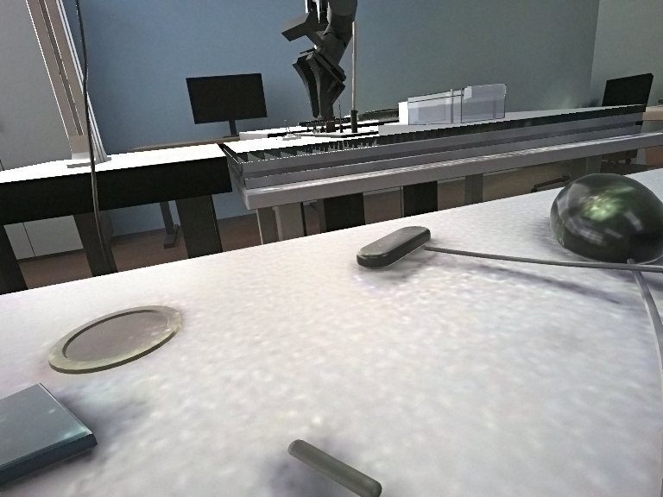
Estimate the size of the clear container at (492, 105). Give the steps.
Actual size ~ 20.9 cm
Edges: (408, 110), (504, 101)
Apparent size = sqrt((504 - 408)**2 + (110 - 101)**2) = 96 px
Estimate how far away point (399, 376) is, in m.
0.142
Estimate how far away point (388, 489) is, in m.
0.100
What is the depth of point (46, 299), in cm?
25.0
